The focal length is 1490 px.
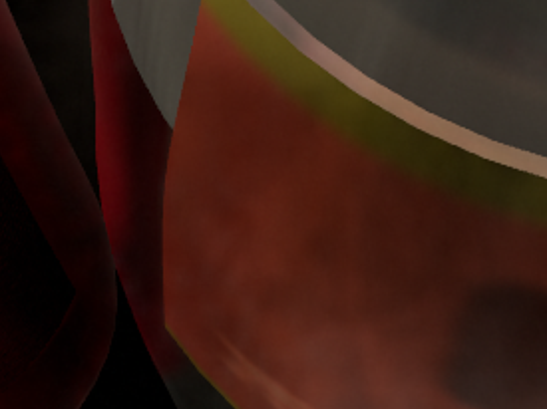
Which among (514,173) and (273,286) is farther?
(273,286)

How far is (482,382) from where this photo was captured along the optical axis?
0.282 ft

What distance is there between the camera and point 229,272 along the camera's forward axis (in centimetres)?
9.4

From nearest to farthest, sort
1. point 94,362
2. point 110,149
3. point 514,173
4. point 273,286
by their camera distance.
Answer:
point 514,173 → point 273,286 → point 110,149 → point 94,362

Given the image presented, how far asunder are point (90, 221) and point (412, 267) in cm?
10.1

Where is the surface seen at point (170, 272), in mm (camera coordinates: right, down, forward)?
(-7, 5, 106)

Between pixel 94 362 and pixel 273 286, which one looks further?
pixel 94 362

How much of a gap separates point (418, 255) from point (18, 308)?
86 mm

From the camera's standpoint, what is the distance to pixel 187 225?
9.5 centimetres

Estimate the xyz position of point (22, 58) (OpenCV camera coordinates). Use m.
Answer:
(-0.024, -0.014, 0.143)

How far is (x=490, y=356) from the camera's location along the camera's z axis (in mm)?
83

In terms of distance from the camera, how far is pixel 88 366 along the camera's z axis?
0.188 m

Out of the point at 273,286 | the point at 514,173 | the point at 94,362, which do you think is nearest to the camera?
the point at 514,173

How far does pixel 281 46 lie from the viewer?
7.2 centimetres

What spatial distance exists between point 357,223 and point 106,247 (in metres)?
0.110

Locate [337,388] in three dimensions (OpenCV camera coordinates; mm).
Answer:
(4, 12, 96)

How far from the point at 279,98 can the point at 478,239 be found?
0.49 inches

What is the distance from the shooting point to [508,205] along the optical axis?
7.1cm

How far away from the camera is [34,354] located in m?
0.168

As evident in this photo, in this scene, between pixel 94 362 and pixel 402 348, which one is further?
pixel 94 362

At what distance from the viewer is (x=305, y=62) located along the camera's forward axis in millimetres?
72
